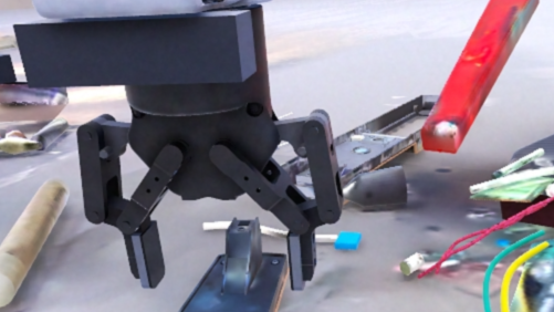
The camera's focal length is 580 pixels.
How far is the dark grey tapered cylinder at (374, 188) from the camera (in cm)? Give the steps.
True span ≈ 3.0 cm
Opposite edges: (372, 171), (376, 205)
Apparent span = √((376 - 372)² + (205 - 171)²) = 34 px
Distance = focal length × true span / apparent span = 580 × 3.0 / 34 = 51.2 cm
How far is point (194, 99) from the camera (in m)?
0.275
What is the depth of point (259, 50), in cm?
29.1
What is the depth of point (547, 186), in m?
0.410
